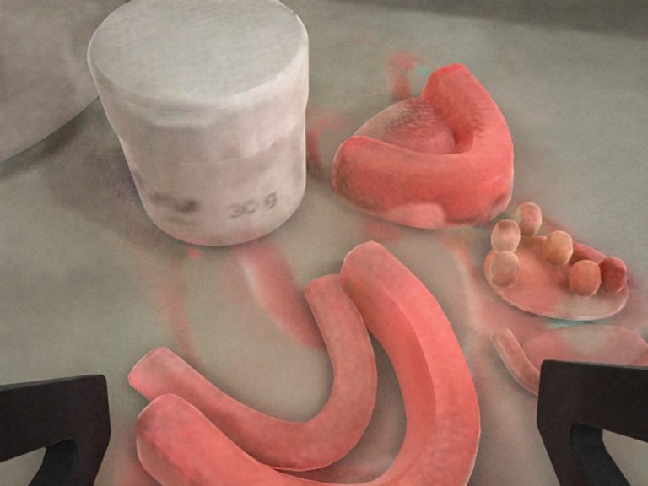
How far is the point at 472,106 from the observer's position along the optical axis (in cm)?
16.3

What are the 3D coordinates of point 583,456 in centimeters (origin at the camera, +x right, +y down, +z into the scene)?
(4.4, 3.7, 9.5)

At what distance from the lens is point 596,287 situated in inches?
5.29

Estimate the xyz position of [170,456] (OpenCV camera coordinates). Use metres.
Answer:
(-0.028, 0.039, 0.101)

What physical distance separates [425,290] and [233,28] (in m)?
0.075

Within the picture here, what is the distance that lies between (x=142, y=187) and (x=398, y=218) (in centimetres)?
6.9

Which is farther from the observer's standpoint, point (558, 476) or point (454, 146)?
point (454, 146)

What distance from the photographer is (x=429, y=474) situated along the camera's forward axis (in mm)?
101

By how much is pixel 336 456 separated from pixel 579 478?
0.045m

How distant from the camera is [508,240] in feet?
0.466

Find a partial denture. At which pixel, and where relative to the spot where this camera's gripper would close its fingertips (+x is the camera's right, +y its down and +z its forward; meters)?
(550, 288), offset (0.057, -0.020, 0.027)

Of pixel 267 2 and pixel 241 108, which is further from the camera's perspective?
pixel 267 2

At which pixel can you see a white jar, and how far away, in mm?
[188,196], 133 mm

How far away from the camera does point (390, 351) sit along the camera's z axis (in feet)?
0.423

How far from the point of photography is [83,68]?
0.590 feet

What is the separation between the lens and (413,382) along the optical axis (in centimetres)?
11.9

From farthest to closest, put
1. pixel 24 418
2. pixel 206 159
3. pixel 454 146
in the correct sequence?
pixel 454 146
pixel 206 159
pixel 24 418

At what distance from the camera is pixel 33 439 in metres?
0.084
